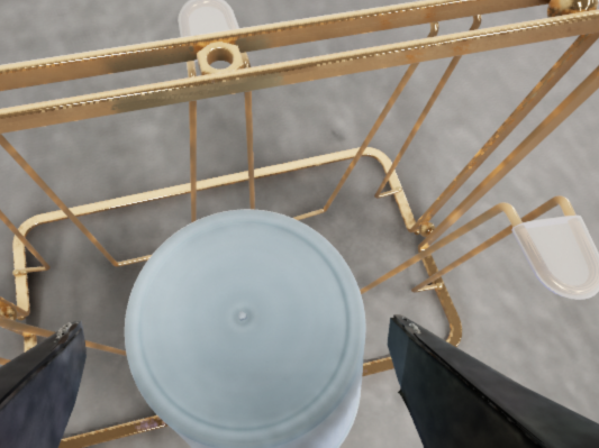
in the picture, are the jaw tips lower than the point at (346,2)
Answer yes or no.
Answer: Yes.
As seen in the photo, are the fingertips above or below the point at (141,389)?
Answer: Above.
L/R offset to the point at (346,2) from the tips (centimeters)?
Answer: Right 8.8 cm.
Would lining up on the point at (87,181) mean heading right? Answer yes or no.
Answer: No.
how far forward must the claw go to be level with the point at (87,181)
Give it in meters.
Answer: 0.173 m.
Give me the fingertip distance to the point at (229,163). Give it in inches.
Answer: 7.1 in.
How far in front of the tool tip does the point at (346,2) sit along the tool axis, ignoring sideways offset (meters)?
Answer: 0.274 m.
